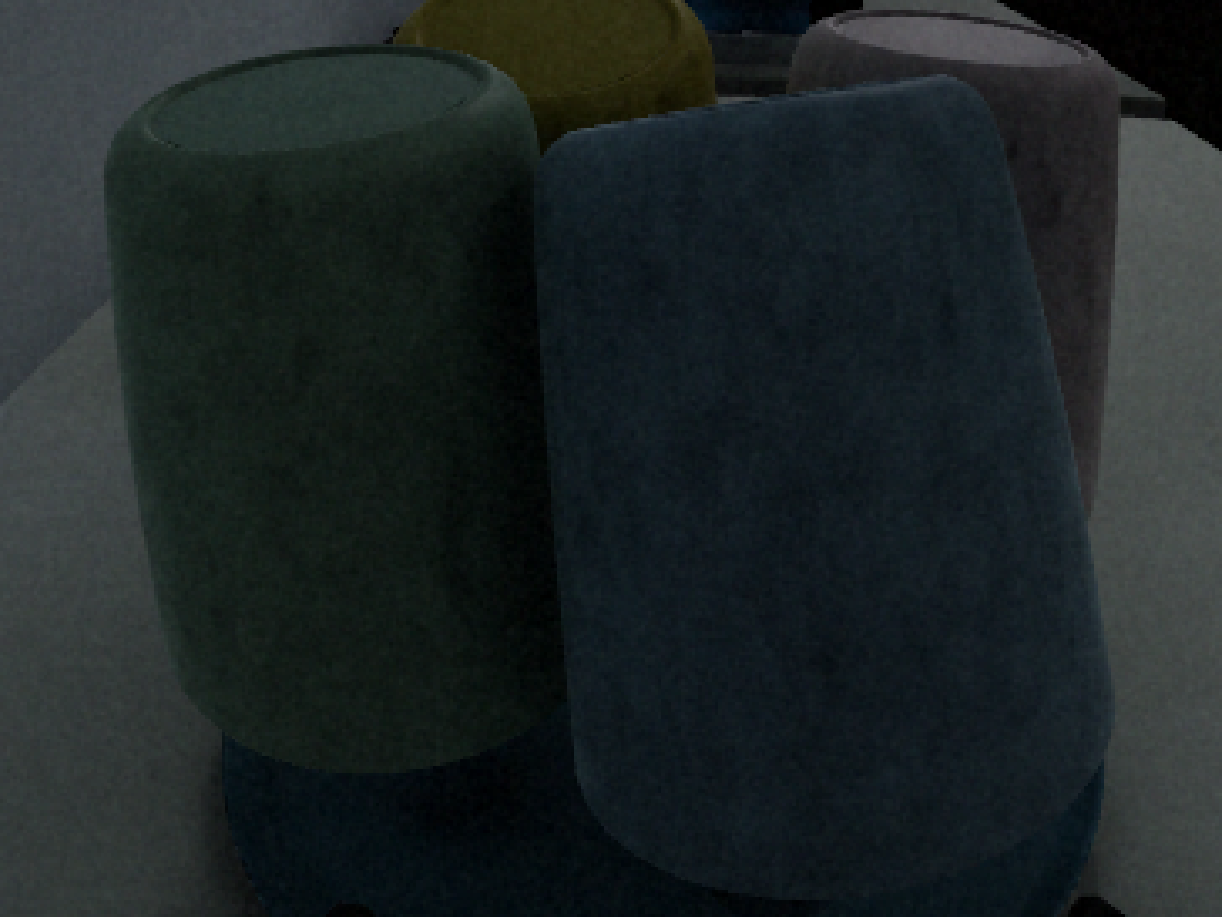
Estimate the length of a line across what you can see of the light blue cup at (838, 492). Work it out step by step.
Real span ≈ 5.9 cm
Edges: (554, 533), (1074, 459)
Span in the image = √((1074 − 554)² + (533 − 459)²) = 525 px
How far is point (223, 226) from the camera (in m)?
0.101
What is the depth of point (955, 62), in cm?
14.7
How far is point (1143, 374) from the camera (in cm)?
34.9
